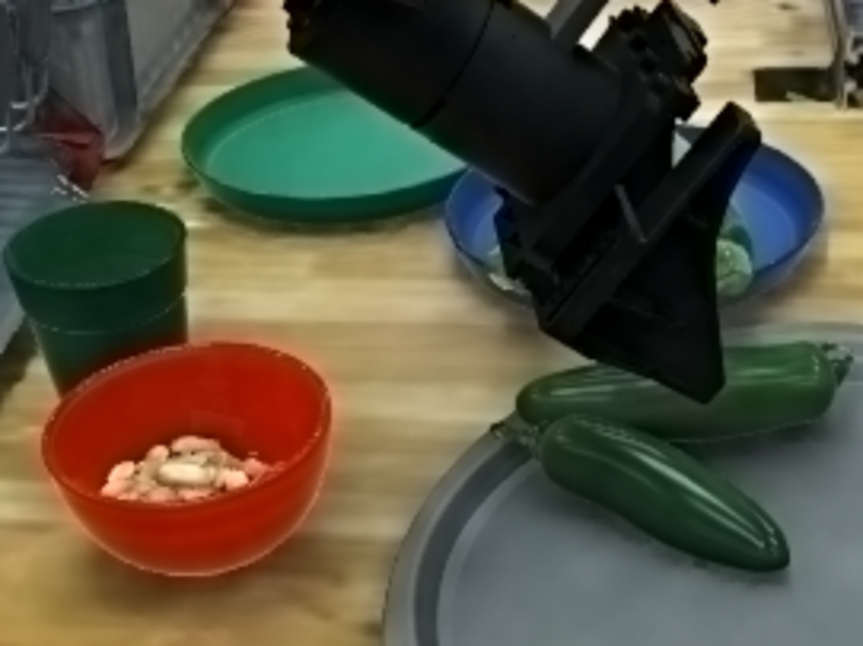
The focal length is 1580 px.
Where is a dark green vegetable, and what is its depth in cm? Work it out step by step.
Pixel: (606, 459)
Edges: (538, 424), (789, 561)
Size in the image = √((789 − 538)² + (561 − 424)²) = 286 px
Physical size ≈ 11.4 cm
Distance from the camera = focal length × physical size / size in the image = 1580 × 11.4 / 286 = 63.0 cm
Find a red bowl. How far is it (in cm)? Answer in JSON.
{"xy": [262, 424], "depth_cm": 64.8}
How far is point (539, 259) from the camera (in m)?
0.562
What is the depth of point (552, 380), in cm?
63.9
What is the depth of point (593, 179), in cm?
54.6
